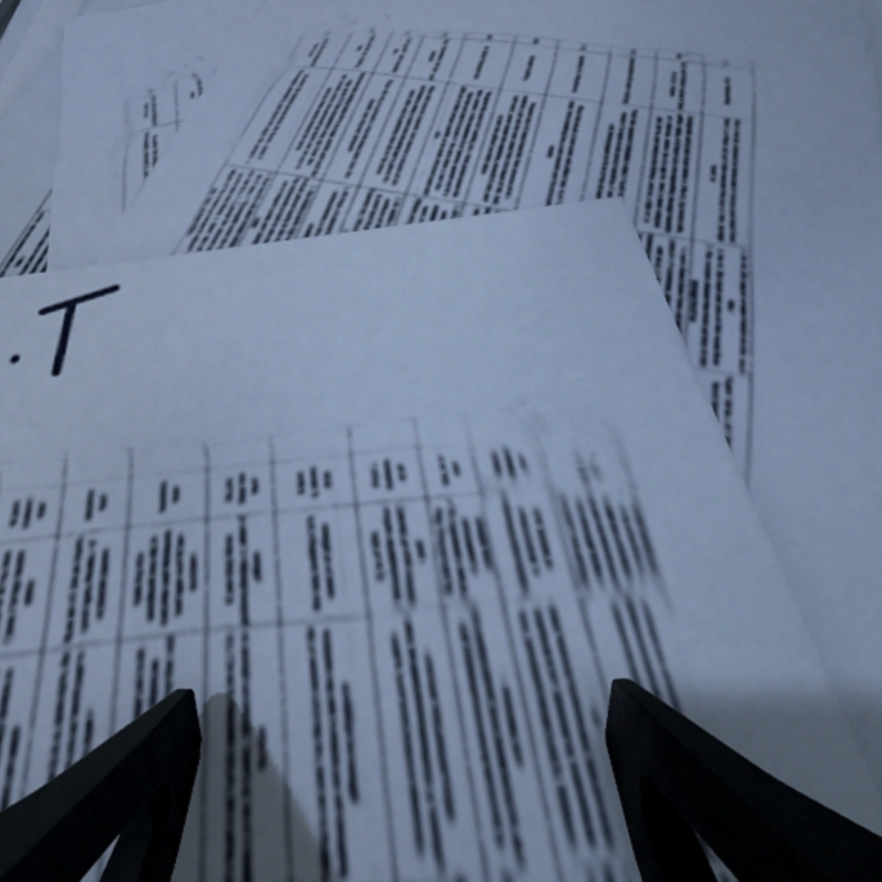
Q: closer to the fingers: pixel (329, 265) or pixel (6, 72)
A: Pixel (329, 265)
